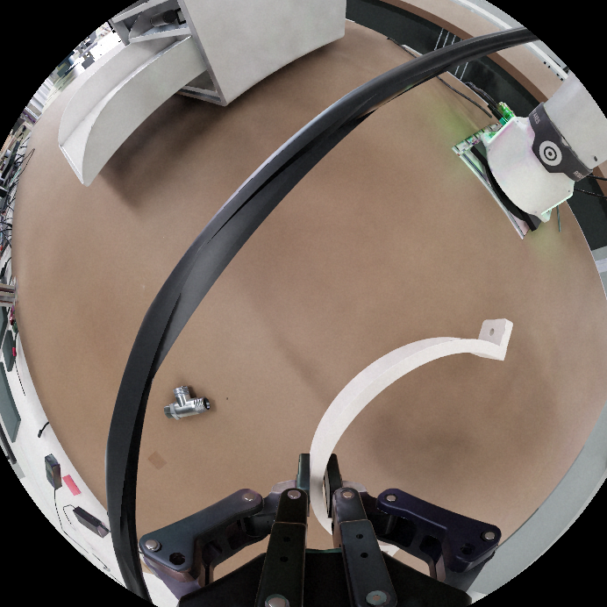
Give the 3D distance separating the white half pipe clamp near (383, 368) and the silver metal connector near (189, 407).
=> 0.225 meters
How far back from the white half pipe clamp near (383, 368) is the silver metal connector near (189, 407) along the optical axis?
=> 0.122 meters
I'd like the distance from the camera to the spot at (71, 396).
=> 0.256 meters
